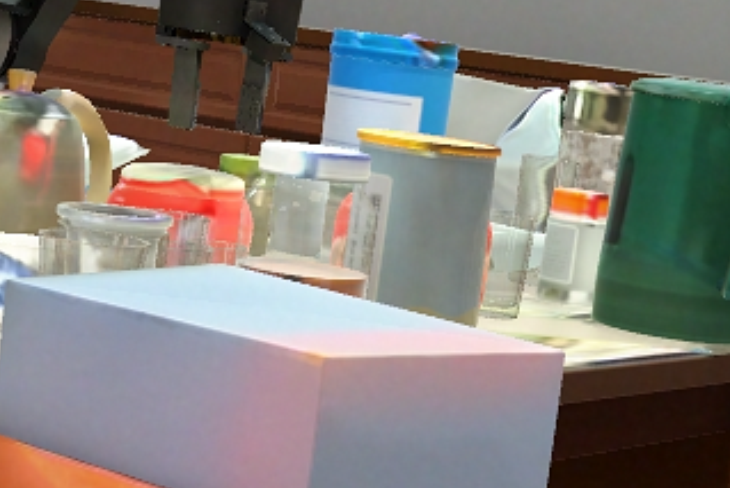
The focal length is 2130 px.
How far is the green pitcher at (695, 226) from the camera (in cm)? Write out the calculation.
True size ~ 21.9 cm
Edges: (675, 341), (722, 85)
Size in pixels = sqrt((722 - 675)**2 + (341 - 85)**2) = 260 px
Distance = focal length * true size / size in pixels = 2130 * 21.9 / 260 = 179.4 cm
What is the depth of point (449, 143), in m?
1.523
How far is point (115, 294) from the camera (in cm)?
103.3
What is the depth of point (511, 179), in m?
2.207
